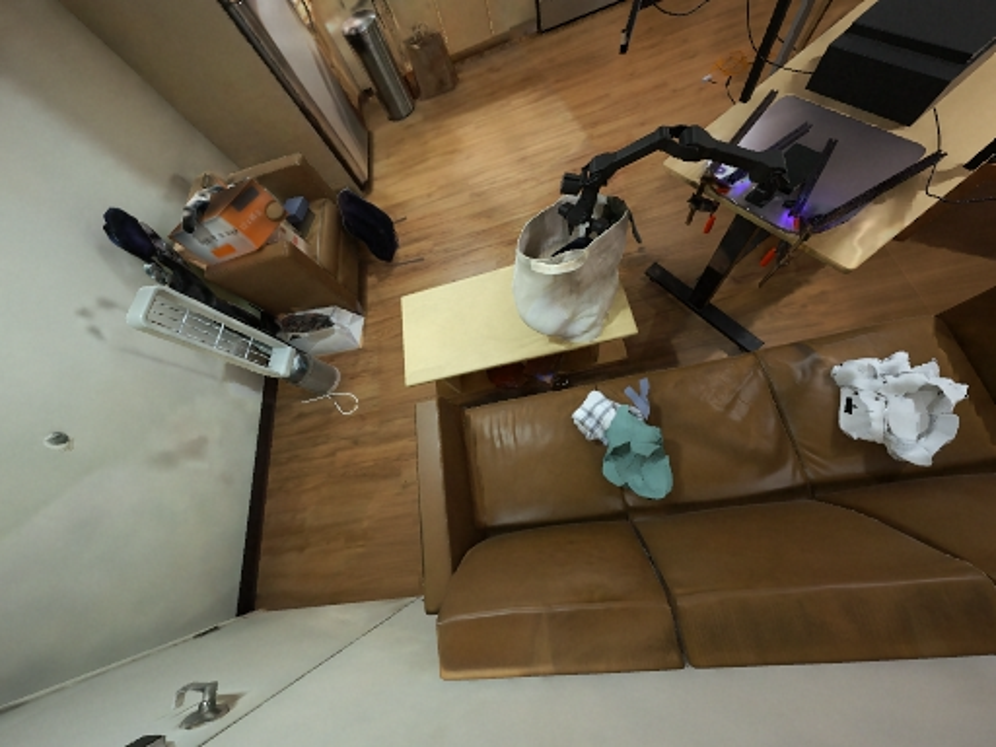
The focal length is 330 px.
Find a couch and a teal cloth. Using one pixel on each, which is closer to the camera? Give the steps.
Couch: at (584, 563), depth ≈ 91.3 cm
Teal cloth: at (640, 448), depth ≈ 109.6 cm
Comparison: 91.3 < 109.6
Closer: couch
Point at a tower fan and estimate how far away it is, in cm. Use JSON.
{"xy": [288, 358], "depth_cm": 186.3}
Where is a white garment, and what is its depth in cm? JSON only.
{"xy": [915, 426], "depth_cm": 99.7}
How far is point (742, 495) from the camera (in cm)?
111.2
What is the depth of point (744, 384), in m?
1.201
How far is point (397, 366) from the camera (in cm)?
211.8
